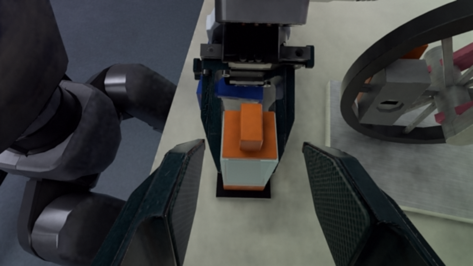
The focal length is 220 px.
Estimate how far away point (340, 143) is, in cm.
20.4
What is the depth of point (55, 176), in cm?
26.3
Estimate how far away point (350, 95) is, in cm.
15.6
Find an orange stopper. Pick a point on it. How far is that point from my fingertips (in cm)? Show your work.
Where the fingertips would meet: pixel (254, 144), depth ≈ 10.4 cm
Orange stopper: pixel (258, 125), depth ≈ 11.6 cm
Ahead = object depth − fingertip depth = 11.6 − 10.4 = 1.2 cm
Right of the fingertips ≈ 0.3 cm
Down from the fingertips ≈ -0.9 cm
Total distance = √(ahead² + right² + down²) = √(1.2² + 0.3² + (-0.9)²) = 1.5 cm
